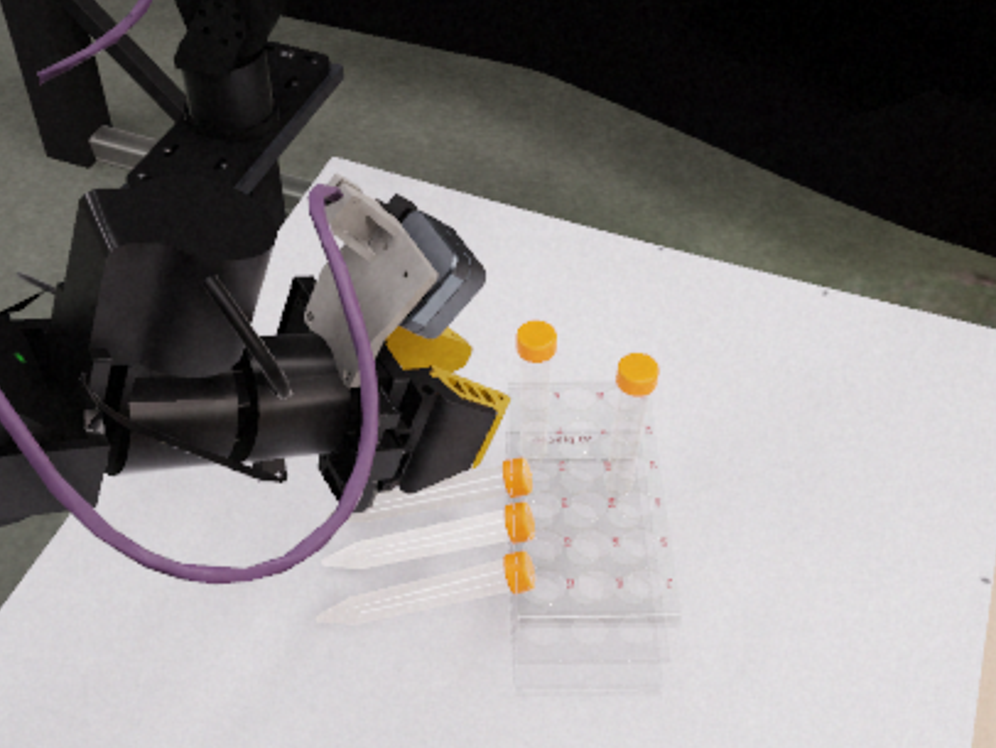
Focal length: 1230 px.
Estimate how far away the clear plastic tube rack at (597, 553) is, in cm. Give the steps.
Real size ~ 17.0 cm
Edges: (587, 382), (598, 696)
Size in pixels = sqrt((598 - 587)**2 + (696 - 382)**2) = 314 px
Distance from the camera = focal length * real size / size in pixels = 1230 * 17.0 / 314 = 66.6 cm
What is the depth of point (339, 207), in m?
0.52
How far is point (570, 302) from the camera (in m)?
0.81
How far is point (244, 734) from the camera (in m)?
0.62
